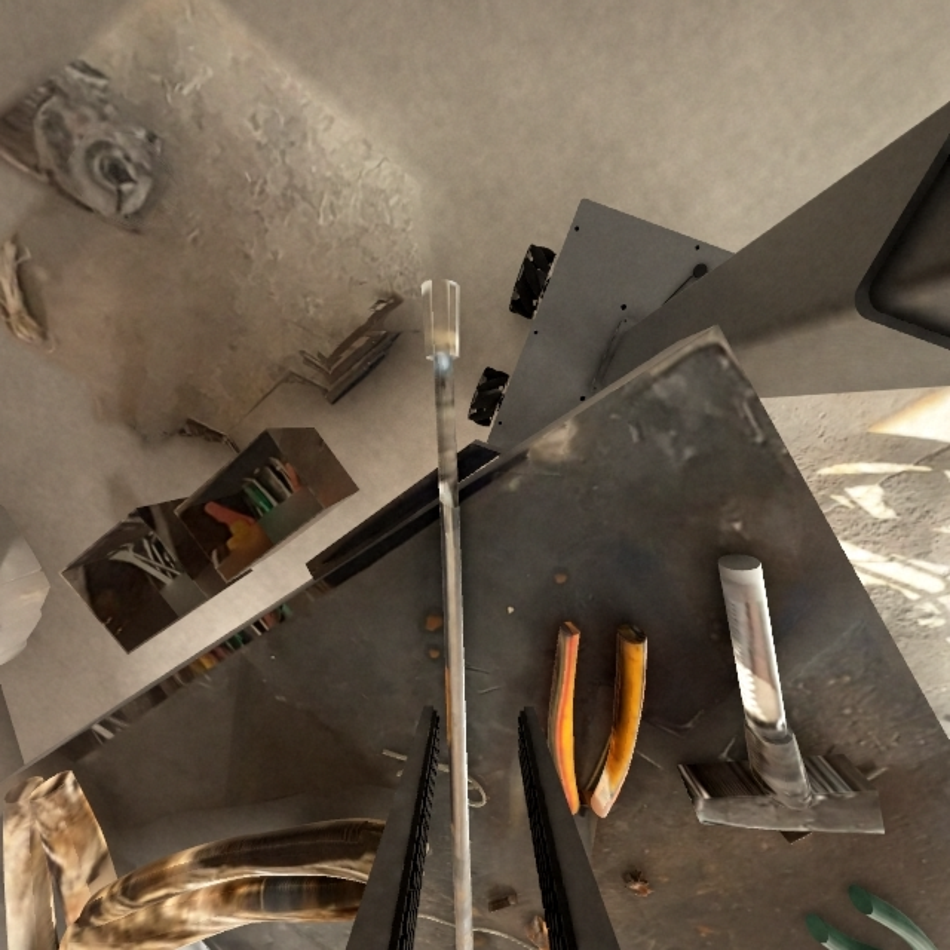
Q1. gripper cam: up or down to line up with the green handled wire cutters near <886, 915>? Tell me briefly.
A1. Nudge it down.

Q2. What move in the gripper's own frame would carry the fingertips to the long metal rod near <446, 291>? Reply in plain English.
A2. Roughly 1.8 cm to the left, 21.7 cm up and 2.3 cm forward.

Q3. Along the hand's own axes, what displacement gets it to the steel hammer near <808, 785>? Answer in a sentence.
A3. It needs 19.8 cm to the right, 6.9 cm down and 5.0 cm forward.

Q4. Give me the side offset to the point at <812, 348>, measured from the fingertips. Tell me briefly.
A4. My estimate is 27.9 cm to the right.

Q5. Determine how far the end effector tips are from the point at <808, 359>. Tell me briefly.
A5. 39.4 cm from the fingertips.

Q6. what depth is the green handled wire cutters near <886, 915> at
Tell me briefly.
A6. I'd estimate 21.0 cm.

Q7. how far the orange handled pliers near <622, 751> from gripper fingers
Tell me briefly.
A7. Distance is 13.5 cm.

